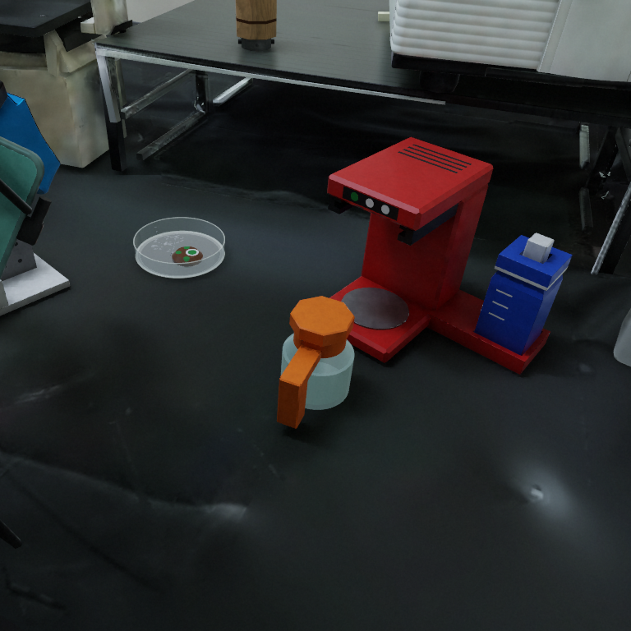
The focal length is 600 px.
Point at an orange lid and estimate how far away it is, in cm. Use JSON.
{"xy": [310, 320], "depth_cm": 43.0}
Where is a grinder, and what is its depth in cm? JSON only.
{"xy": [250, 15], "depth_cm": 63.9}
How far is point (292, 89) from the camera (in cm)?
109.5
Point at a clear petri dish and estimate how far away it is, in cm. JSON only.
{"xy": [158, 252], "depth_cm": 61.9}
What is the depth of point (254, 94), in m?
1.059
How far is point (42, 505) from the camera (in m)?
0.381
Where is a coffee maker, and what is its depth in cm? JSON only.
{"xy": [433, 224], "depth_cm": 45.7}
